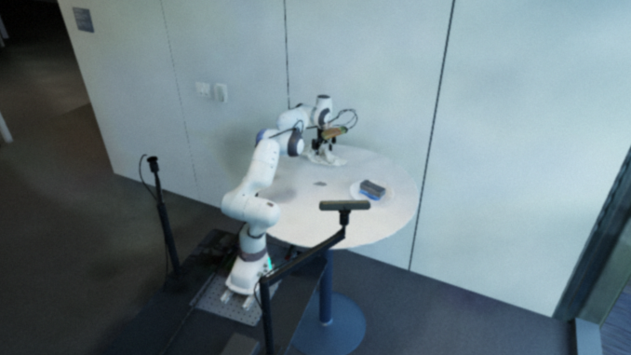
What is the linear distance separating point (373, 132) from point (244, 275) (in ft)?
4.334

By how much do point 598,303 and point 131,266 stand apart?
10.592 feet

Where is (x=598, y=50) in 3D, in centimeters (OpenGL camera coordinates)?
(130.9, 58.5, -185.3)

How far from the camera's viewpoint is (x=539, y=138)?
2.165m

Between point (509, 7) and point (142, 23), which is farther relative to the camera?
point (142, 23)

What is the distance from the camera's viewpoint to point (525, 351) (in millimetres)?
2510

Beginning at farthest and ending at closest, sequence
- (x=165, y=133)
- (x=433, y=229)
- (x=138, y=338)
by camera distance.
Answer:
(x=165, y=133) > (x=433, y=229) > (x=138, y=338)

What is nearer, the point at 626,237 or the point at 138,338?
the point at 138,338

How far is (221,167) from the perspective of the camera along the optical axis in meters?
3.413

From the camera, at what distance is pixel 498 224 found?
253.5cm

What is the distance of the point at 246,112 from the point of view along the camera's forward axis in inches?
117.58

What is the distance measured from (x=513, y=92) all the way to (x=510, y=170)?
47.1cm

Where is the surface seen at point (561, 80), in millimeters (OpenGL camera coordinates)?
(1214, 478, -1980)

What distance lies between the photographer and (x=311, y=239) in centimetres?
175.6

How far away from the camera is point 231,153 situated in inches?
129.04

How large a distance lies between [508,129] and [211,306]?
1.773 m

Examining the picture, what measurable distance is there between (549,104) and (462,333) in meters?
1.508

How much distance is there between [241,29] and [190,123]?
1.011 meters

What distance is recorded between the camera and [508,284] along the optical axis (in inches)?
107.56

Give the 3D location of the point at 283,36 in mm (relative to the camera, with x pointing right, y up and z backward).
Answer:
(-202, 886, -2535)

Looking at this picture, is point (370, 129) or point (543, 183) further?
point (370, 129)

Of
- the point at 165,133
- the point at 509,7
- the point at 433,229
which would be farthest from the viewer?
the point at 165,133

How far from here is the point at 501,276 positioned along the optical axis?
2724 mm
